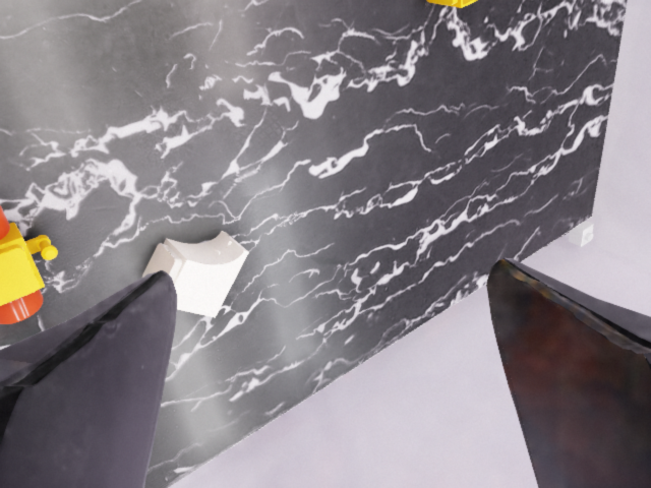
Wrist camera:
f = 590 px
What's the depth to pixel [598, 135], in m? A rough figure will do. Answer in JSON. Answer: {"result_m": 0.62}
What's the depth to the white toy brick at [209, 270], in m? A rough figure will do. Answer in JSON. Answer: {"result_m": 0.36}
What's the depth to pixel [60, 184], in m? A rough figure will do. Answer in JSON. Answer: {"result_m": 0.32}
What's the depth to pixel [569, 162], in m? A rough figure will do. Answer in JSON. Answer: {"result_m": 0.61}
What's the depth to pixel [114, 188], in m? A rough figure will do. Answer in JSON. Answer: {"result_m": 0.34}
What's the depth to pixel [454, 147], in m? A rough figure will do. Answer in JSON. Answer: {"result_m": 0.50}
